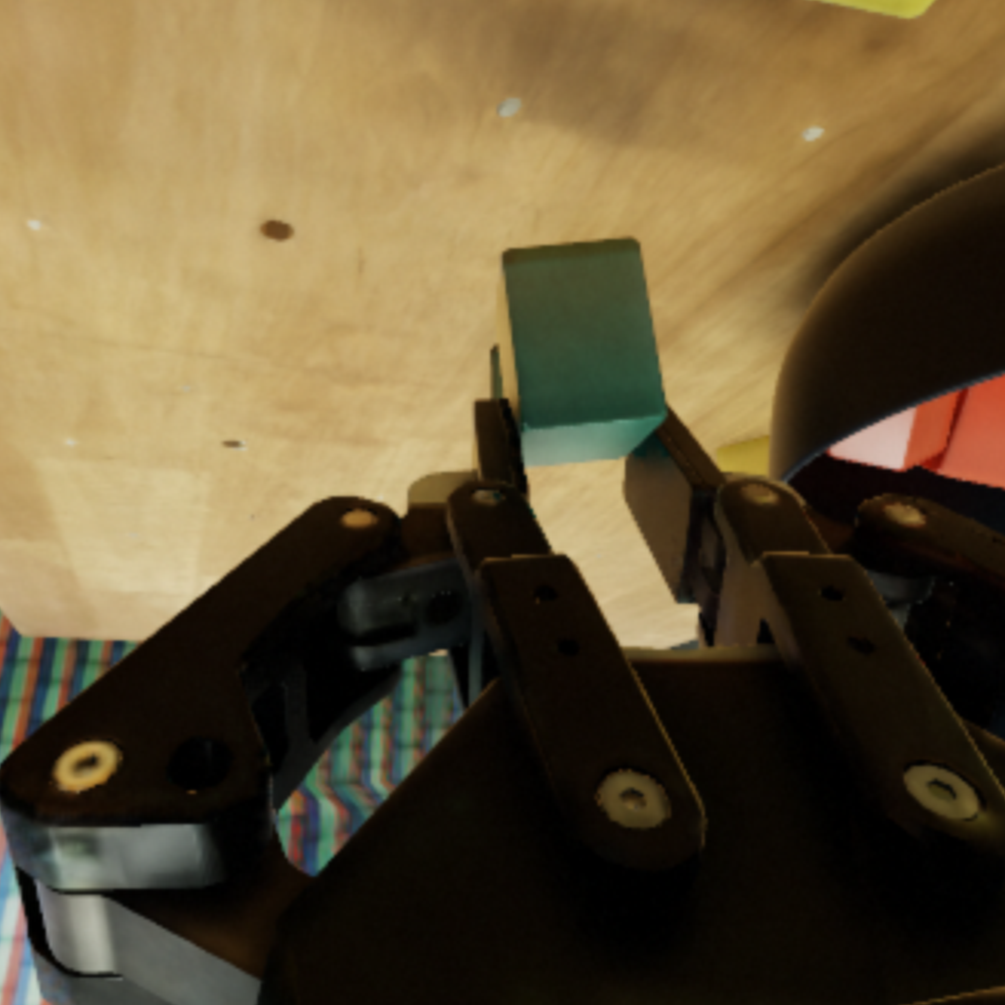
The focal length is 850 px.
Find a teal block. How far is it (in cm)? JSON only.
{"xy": [583, 356], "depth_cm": 14.3}
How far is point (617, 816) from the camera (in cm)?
6.6
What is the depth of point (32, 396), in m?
0.326
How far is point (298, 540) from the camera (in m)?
0.109
